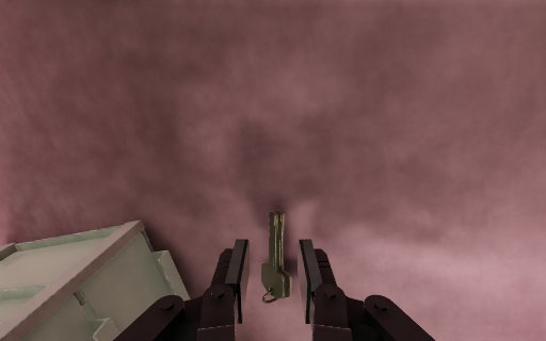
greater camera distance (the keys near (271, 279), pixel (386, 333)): The keys near (271, 279).
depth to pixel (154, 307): 11.0 centimetres.
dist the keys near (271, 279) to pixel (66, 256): 13.7 centimetres.
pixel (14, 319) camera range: 12.5 centimetres.
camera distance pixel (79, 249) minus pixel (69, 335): 5.7 centimetres.
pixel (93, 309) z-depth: 15.6 centimetres.
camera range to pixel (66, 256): 19.4 centimetres.
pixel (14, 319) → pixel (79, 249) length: 7.7 centimetres.
